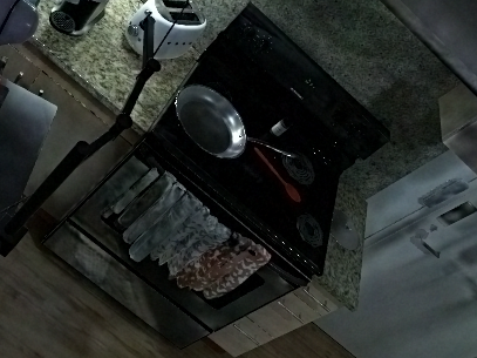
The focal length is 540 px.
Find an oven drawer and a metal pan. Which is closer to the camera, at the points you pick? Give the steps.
Oven drawer: pixel (70, 234), depth ~ 217.3 cm
Metal pan: pixel (223, 140), depth ~ 195.9 cm
Depths: 195.9 < 217.3
Answer: metal pan
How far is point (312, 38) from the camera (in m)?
2.14
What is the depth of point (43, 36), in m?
1.79
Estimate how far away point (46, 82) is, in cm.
187.7
